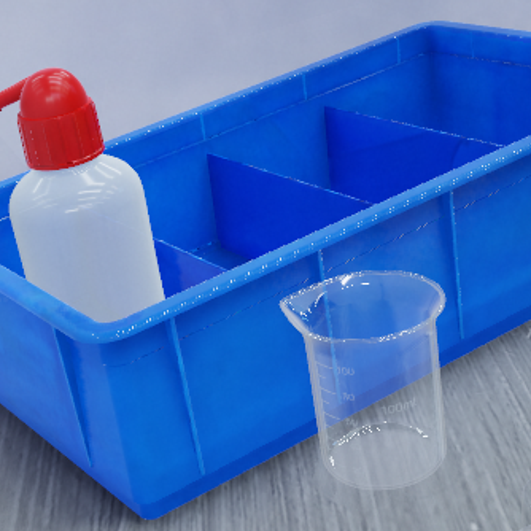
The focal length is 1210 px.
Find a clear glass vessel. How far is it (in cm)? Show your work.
Location: (375, 345)
Opposite edges: (354, 272), (413, 484)
Apparent span = √((413 - 354)² + (484 - 272)²) = 220 px
Actual span ≈ 8.5 cm
Depth = focal length · actual span / apparent span = 1210 · 8.5 / 220 = 46.8 cm
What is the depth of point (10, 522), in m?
0.50
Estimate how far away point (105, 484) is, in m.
0.50
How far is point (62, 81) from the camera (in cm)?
49.2
